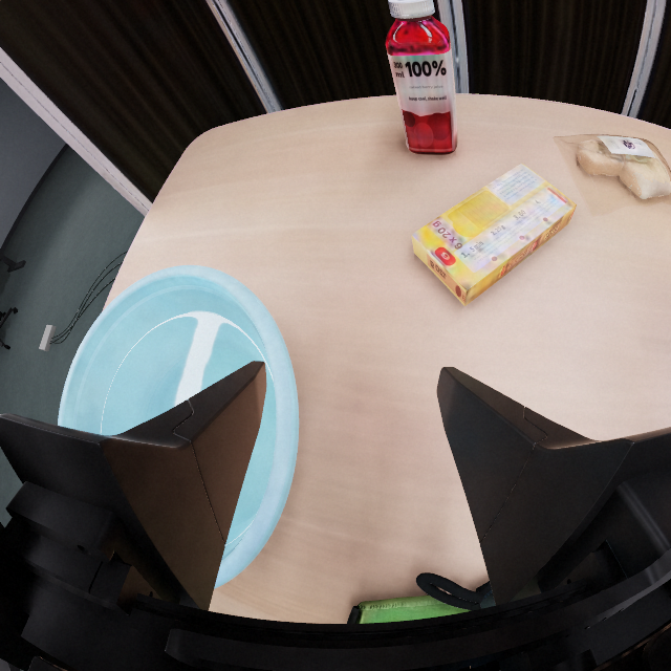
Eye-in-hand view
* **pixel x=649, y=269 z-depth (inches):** 8.8
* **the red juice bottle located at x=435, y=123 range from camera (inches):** 11.5
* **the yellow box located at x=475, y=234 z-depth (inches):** 10.2
